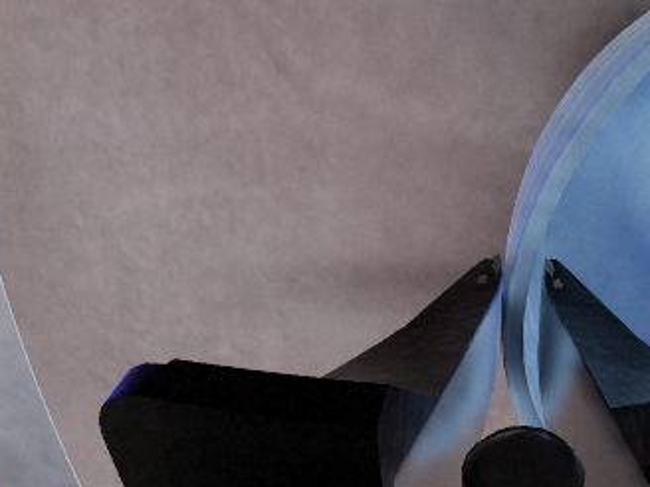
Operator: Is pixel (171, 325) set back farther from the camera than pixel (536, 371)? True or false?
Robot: true
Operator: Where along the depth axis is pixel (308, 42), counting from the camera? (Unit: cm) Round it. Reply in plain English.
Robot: The camera is 16 cm from pixel (308, 42).
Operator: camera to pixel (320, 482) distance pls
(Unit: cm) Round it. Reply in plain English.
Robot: Looks like 6 cm.
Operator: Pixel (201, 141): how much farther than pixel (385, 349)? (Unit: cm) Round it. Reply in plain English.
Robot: It's 8 cm deeper.
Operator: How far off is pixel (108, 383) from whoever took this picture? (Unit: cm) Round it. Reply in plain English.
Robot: The depth is 21 cm.
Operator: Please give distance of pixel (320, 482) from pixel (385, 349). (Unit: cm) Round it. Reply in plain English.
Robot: Around 3 cm, point to point.
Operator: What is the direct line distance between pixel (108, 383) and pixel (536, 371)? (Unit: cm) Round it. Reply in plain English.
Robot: Around 14 cm.
